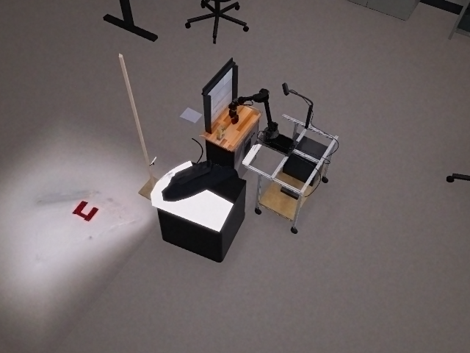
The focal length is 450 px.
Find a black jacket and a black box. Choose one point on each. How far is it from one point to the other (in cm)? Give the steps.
Black jacket: pixel (186, 185), depth ≈ 285.2 cm
Black box: pixel (180, 224), depth ≈ 287.6 cm
Gap across the image ≈ 25.4 cm
Depth gap = 287.6 − 285.2 = 2.4 cm
Straight-line distance = √(gap across the image² + depth gap²) = √(25.4² + 2.4²) = 25.5 cm
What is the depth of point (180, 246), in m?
3.17
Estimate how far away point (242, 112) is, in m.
3.19
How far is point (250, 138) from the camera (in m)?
3.22
